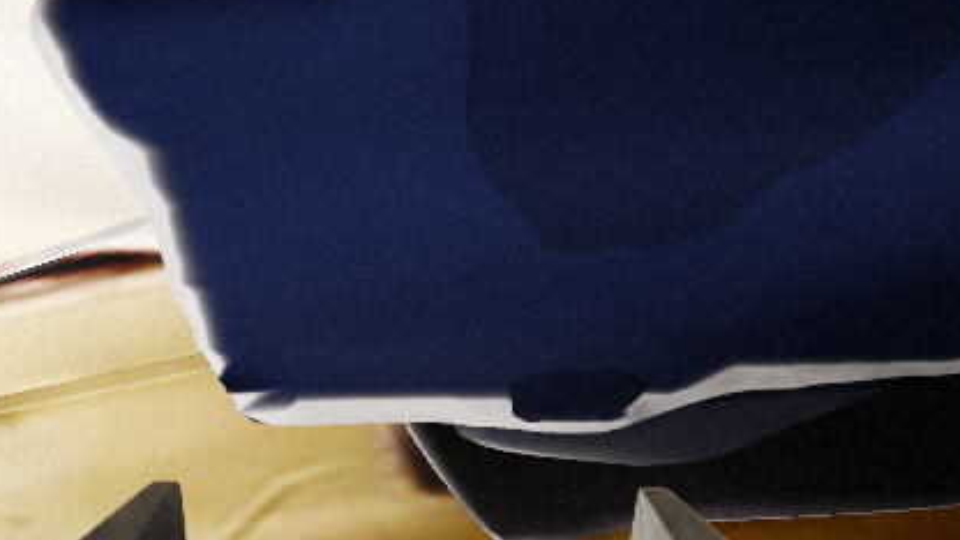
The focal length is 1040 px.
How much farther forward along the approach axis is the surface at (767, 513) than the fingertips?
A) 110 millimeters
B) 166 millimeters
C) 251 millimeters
C) 251 millimeters
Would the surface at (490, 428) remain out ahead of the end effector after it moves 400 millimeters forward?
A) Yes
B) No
B) No
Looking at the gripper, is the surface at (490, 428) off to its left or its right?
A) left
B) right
B) right
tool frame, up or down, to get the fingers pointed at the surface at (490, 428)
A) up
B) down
B) down
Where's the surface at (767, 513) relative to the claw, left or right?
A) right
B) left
A) right
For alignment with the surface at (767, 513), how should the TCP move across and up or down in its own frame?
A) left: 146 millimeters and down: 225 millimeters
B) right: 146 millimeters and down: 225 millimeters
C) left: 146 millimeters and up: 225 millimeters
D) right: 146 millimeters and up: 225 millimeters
B) right: 146 millimeters and down: 225 millimeters
